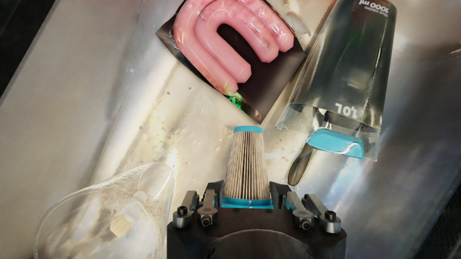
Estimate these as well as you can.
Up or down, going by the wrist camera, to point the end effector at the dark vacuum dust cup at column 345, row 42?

Up

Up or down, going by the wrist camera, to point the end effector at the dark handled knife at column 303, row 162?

Up

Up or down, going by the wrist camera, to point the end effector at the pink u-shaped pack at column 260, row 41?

Up

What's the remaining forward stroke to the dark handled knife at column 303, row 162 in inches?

2.4 inches

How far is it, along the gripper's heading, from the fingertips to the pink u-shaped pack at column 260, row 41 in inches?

1.6 inches

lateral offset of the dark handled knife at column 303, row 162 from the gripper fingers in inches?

3.1 inches right

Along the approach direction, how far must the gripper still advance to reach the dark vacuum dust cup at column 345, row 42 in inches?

0.8 inches

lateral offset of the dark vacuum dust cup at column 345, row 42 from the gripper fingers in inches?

4.3 inches right

